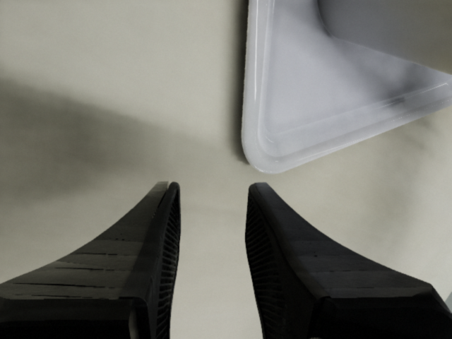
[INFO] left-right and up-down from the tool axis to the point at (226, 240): Right by 0.9 centimetres; down by 6.5 centimetres
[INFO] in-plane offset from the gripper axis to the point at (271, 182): Right by 3.7 centimetres; down by 3.5 centimetres
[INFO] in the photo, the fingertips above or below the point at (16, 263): Above
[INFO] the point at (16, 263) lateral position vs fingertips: Left by 7.6 centimetres
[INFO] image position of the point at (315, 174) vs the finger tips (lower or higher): Higher
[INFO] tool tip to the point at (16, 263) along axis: 0.7 centimetres
